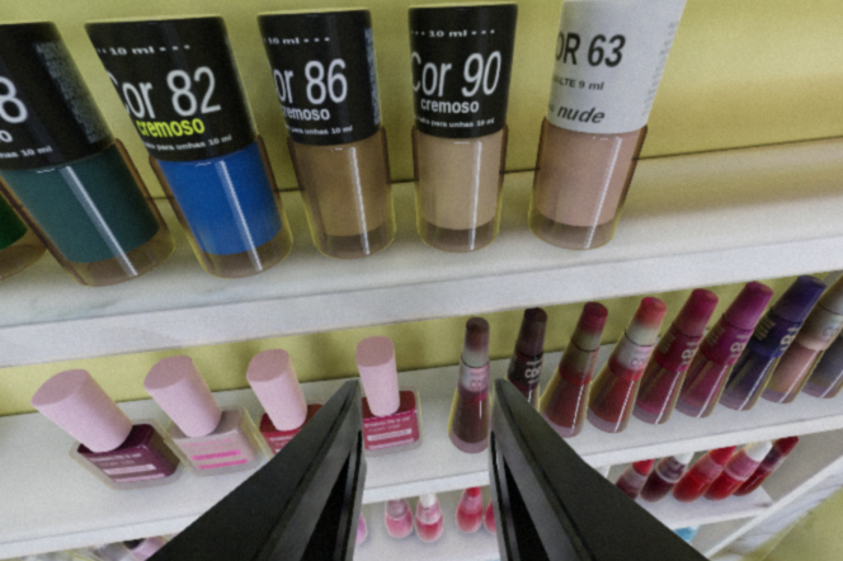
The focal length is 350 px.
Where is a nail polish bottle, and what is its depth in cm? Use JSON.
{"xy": [125, 453], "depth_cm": 16.9}
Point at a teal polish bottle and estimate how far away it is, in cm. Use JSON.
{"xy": [121, 235], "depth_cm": 10.3}
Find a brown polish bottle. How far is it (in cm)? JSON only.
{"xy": [356, 221], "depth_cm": 10.6}
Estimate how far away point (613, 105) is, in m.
0.088
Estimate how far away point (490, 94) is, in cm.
8.9
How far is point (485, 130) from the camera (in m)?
0.093
